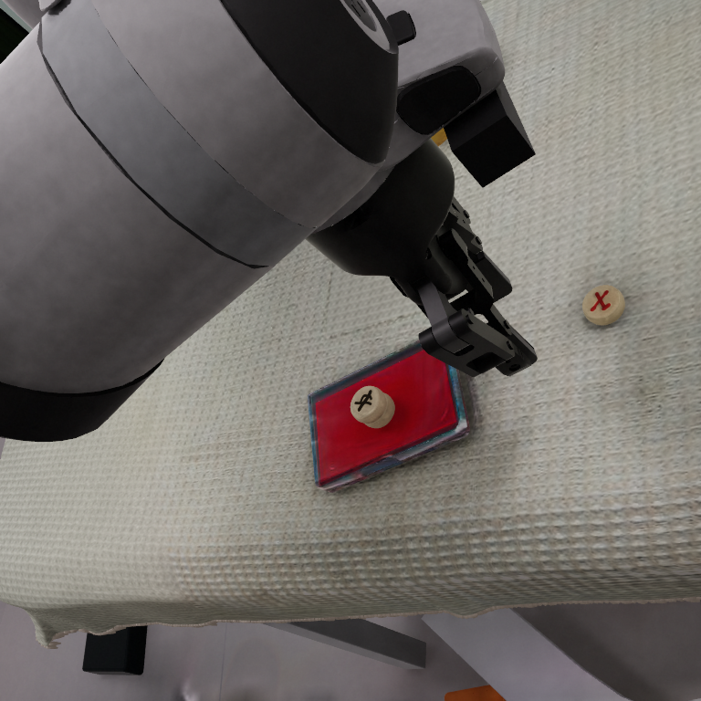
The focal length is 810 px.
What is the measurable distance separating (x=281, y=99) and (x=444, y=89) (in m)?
0.13

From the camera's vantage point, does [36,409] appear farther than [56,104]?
Yes

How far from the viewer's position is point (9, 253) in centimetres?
21.4

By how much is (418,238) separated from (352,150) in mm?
156

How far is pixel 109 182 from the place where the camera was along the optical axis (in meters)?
0.20

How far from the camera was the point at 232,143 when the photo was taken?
201mm

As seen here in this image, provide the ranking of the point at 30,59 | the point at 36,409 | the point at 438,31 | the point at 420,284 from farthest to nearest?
1. the point at 420,284
2. the point at 438,31
3. the point at 36,409
4. the point at 30,59

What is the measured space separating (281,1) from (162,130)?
4.2 cm

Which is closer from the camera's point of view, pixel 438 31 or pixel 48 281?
pixel 48 281

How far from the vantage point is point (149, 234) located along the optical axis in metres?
0.21

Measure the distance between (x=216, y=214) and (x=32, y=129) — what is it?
5.1 centimetres

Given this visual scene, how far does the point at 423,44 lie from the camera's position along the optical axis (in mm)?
314

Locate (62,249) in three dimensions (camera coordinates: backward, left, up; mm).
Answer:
(-212, 75, 26)

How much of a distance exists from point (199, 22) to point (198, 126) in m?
0.02

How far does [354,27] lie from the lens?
0.21 metres

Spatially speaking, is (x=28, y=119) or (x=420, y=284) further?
(x=420, y=284)

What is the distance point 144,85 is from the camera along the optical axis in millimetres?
197

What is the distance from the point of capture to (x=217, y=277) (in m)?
0.23

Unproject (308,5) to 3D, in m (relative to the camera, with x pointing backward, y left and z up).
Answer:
(-0.200, 0.010, 0.085)

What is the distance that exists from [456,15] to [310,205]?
0.458 feet

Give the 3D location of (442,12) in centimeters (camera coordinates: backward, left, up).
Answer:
(-32.1, -3.6, 13.4)

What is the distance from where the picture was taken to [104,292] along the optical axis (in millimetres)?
220

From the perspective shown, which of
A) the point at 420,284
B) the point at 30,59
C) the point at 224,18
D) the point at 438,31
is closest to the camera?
the point at 224,18
